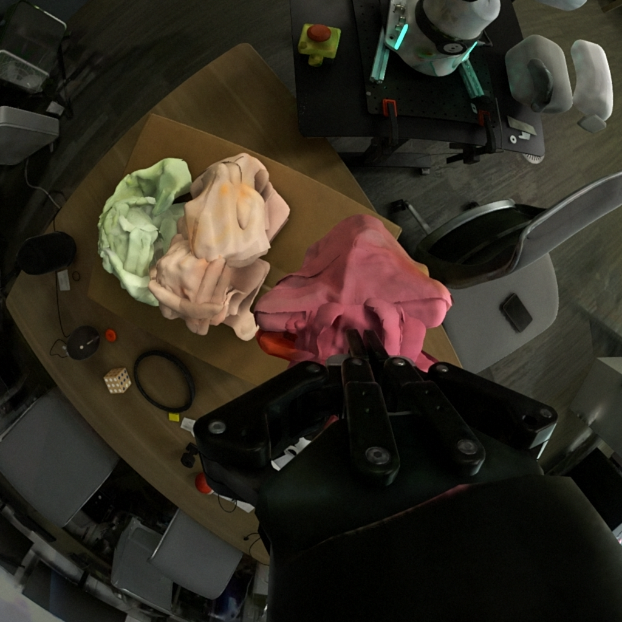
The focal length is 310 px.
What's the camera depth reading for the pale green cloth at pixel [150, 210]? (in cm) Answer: Around 40.7 centimetres
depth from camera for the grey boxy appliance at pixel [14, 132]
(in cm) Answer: Around 83.3 centimetres
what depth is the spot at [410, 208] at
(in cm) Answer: Around 123.9 centimetres
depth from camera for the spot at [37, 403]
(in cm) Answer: Around 87.7 centimetres
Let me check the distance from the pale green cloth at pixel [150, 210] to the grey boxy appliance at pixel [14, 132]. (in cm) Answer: Around 152.8 centimetres
